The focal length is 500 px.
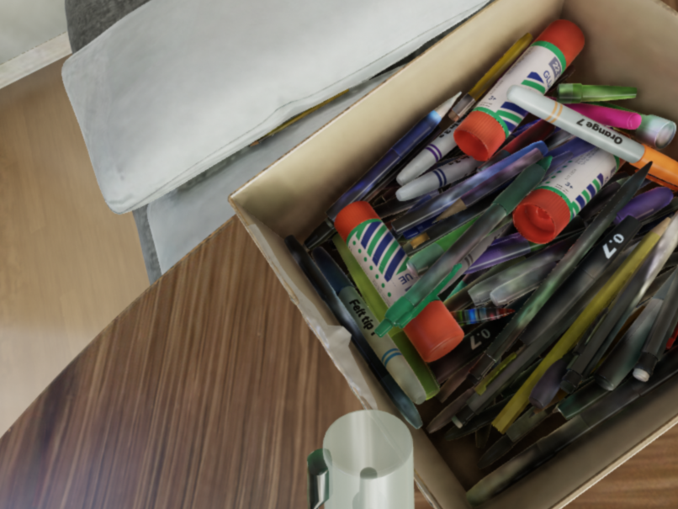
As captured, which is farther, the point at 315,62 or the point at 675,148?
the point at 315,62

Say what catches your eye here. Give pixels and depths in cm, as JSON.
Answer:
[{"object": "pen", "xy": [421, 299], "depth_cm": 24.7}, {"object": "grey pillow", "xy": [172, 55], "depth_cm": 72.5}, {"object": "marker", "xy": [540, 105], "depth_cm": 25.7}]

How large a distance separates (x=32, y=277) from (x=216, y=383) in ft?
5.178

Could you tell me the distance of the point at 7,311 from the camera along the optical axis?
164.3 cm

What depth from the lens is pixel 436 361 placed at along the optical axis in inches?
10.76

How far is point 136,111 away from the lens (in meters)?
0.704

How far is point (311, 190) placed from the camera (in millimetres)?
301

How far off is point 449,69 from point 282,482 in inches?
10.73

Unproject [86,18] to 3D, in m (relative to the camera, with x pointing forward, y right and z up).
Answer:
(1.290, -0.651, 0.615)

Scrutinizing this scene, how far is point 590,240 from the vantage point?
0.255 meters

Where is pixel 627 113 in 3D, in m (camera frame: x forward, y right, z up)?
(0.261, 0.161, 0.079)

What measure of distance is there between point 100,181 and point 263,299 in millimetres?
485

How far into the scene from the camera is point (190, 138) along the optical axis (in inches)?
27.47

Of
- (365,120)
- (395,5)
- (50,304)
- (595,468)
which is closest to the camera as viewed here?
(595,468)

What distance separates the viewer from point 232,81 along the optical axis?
2.286 feet

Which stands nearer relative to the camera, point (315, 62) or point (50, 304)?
point (315, 62)

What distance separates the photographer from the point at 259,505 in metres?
0.324

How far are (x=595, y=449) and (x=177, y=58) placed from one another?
0.717 m
